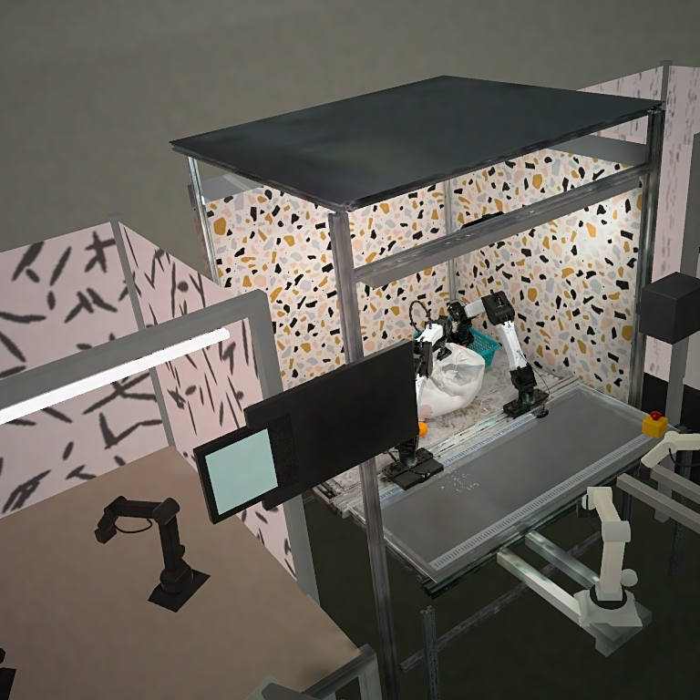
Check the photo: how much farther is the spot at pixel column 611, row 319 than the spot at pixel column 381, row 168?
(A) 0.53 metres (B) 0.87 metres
(B)
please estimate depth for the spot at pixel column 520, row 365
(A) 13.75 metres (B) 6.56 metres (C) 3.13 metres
(C)
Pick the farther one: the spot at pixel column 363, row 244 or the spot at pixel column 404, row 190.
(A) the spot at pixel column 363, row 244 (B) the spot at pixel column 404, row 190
(A)
